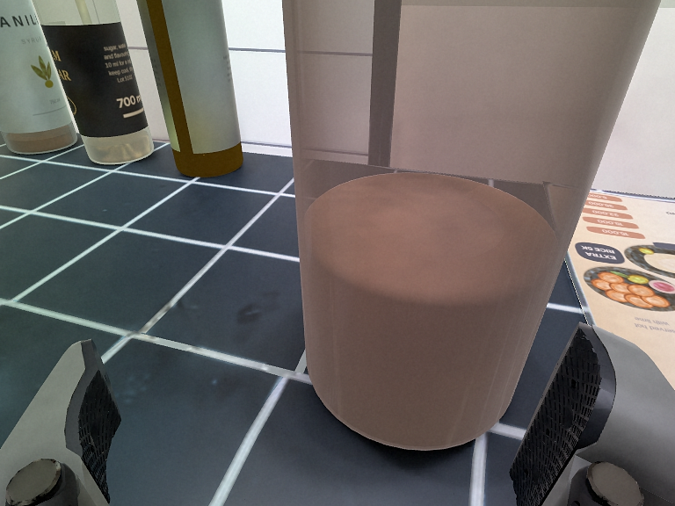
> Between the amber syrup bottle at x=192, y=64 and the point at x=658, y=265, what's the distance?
around 40.9 centimetres
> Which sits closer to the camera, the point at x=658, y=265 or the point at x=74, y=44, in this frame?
the point at x=658, y=265
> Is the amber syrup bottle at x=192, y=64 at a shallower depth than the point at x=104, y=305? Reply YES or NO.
NO
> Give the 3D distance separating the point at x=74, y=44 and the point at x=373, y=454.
around 44.5 centimetres
